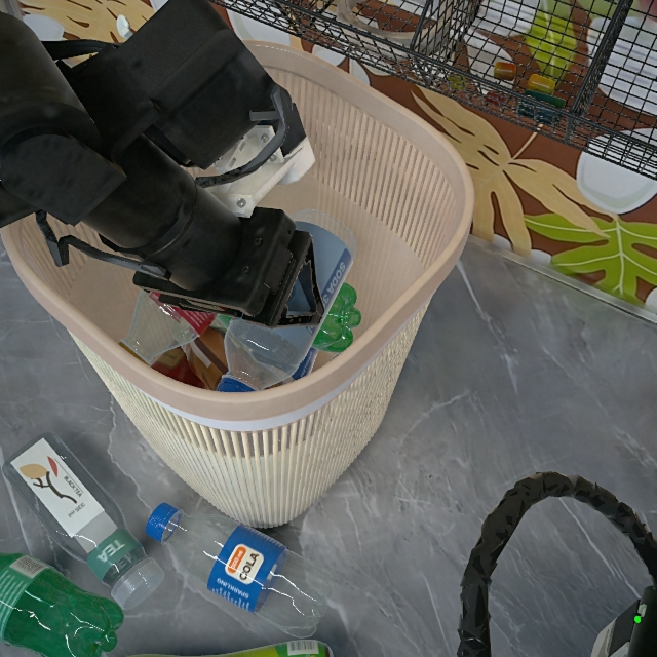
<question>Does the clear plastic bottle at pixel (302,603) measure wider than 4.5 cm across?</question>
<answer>Yes.</answer>
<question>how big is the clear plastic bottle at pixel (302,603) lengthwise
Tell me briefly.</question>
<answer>Best guess, 14.5 cm.</answer>
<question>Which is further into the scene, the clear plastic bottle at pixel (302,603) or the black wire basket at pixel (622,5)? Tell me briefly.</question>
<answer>It's the clear plastic bottle.</answer>
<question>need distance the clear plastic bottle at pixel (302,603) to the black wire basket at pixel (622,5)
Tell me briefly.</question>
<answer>I get 45.5 cm.</answer>
